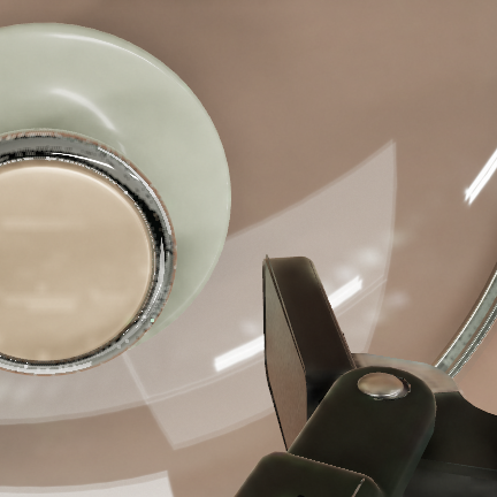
Lining the jaws up with the spot at pixel (177, 223) requires a translation of 2 cm right and 0 cm up.
In the camera picture, the vertical way to aim at the spot at pixel (123, 131) is up.
With the gripper as reference, the spot at pixel (123, 262) sits to the right.
In the photo, the spot at pixel (123, 131) is found to the right of the gripper.
